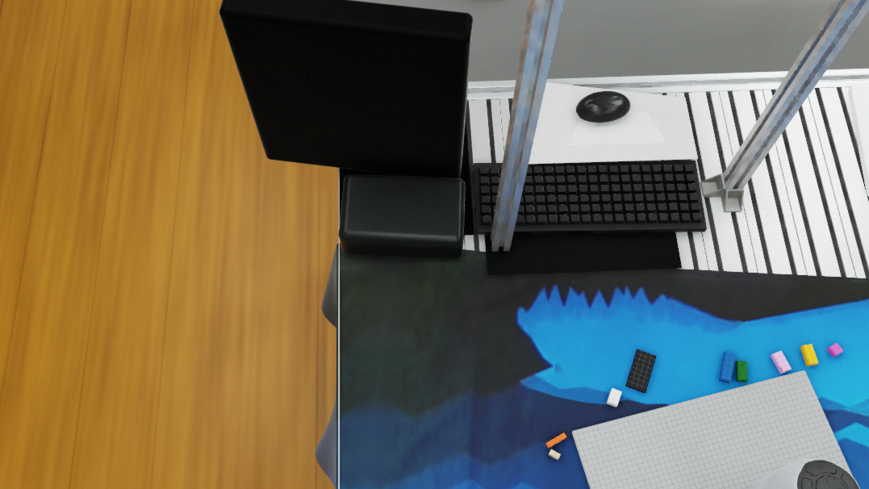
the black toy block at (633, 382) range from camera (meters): 1.36
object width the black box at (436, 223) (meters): 0.13
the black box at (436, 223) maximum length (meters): 0.20
